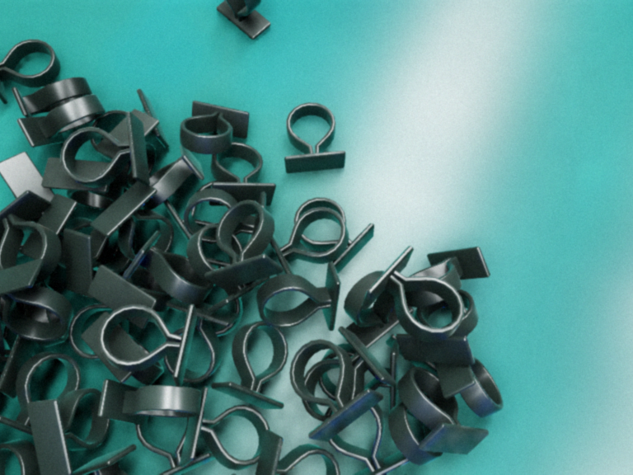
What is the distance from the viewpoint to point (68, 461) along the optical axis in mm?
107

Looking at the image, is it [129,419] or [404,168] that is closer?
[129,419]

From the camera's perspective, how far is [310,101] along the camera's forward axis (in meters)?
0.148

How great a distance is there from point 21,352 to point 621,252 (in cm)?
14.0

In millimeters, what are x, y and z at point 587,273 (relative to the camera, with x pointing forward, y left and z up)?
(135, -65, -9)

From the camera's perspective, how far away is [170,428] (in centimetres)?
12.4

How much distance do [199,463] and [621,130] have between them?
0.131 m

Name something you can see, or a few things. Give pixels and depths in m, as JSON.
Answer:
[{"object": "heaped black ring clip", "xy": [368, 358], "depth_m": 0.110}]

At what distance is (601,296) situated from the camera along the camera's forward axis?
0.436 feet

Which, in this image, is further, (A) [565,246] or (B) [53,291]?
(A) [565,246]

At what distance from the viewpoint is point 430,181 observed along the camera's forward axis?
0.141 metres

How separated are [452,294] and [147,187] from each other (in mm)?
70

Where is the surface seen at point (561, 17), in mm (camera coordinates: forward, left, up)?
(156, -68, 61)

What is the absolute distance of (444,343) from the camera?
0.110 metres

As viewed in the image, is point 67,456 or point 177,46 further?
point 177,46

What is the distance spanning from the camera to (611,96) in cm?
14.9

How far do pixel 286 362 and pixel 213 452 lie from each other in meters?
0.025

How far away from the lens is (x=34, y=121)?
133 mm
